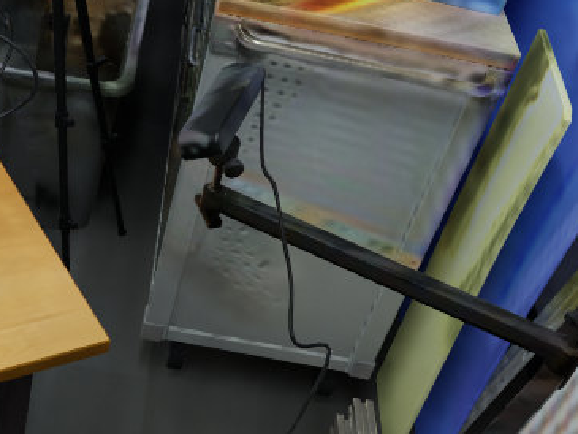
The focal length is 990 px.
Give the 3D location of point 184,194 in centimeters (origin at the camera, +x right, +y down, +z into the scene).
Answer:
(-20.0, -4.3, 186.5)

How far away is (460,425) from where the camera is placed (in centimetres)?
204.6

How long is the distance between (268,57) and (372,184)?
0.33 m

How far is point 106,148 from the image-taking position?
7.418 feet

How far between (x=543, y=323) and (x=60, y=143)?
1.01 m

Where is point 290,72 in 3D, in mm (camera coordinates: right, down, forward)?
(0, -249, 1720)

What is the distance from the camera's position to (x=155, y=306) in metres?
2.05

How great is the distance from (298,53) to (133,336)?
93.7cm

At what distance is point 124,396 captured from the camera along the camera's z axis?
214.2 cm

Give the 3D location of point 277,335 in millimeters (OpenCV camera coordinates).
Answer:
(-27, 252, 2127)

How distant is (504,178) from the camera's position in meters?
1.83

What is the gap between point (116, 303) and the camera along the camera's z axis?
92.51 inches

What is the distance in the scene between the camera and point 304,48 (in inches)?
64.07

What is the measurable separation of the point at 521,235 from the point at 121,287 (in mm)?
971

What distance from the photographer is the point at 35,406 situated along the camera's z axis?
2056 millimetres

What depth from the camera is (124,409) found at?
83.29 inches
